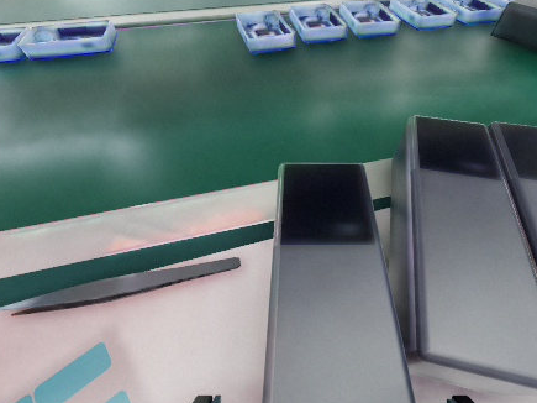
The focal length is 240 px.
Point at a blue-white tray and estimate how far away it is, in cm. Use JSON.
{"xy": [259, 32], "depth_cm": 40.1}
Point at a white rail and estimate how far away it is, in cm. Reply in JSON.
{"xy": [20, 242], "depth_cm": 16.8}
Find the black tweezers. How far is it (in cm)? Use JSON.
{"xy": [51, 301], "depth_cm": 13.2}
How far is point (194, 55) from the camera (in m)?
0.36
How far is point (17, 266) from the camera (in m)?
0.16
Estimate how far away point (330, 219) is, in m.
0.12
